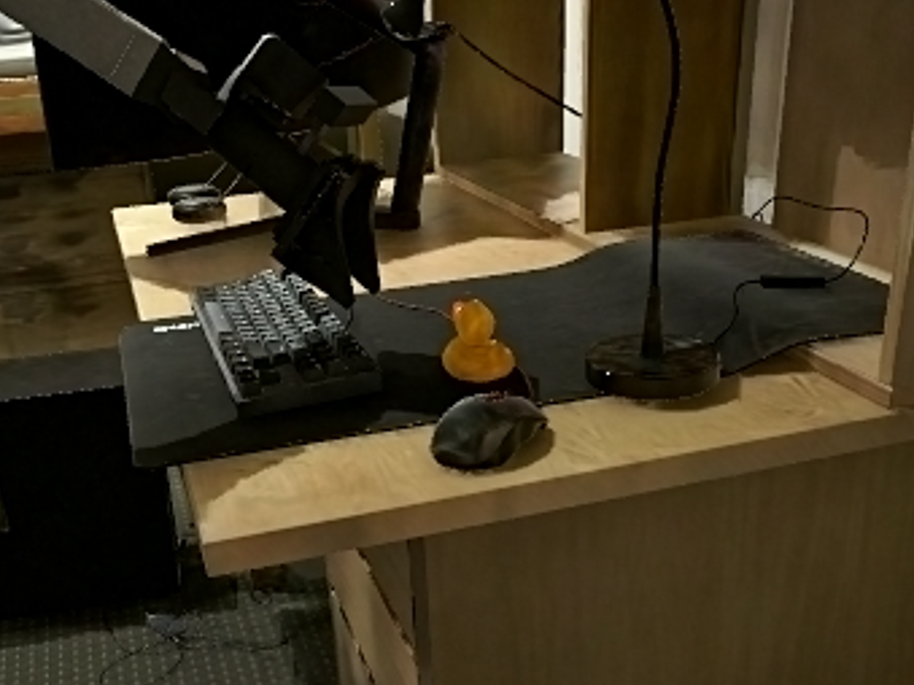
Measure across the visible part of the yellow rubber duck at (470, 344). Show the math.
Actual size ≈ 7.4 cm
Endpoints: (453, 312), (489, 380)
Apparent size = √((489 − 453)² + (380 − 312)²) = 77 px
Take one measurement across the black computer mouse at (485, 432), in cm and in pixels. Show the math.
Actual size ≈ 6.2 cm
Endpoints: (457, 402), (509, 458)
Apparent size = √((509 − 457)² + (458 − 402)²) = 76 px
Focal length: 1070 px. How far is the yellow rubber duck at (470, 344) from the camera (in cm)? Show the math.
Depth = focal length × actual size / apparent size = 1070 × 7.4 / 77 = 102.8 cm
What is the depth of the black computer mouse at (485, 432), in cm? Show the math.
Depth = focal length × actual size / apparent size = 1070 × 6.2 / 76 = 87.3 cm
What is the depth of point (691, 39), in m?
1.357
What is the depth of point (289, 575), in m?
2.131
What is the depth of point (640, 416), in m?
0.905
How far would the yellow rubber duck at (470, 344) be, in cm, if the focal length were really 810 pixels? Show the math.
Depth = focal length × actual size / apparent size = 810 × 7.4 / 77 = 77.8 cm
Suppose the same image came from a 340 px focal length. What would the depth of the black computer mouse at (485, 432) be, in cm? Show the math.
Depth = focal length × actual size / apparent size = 340 × 6.2 / 76 = 27.7 cm
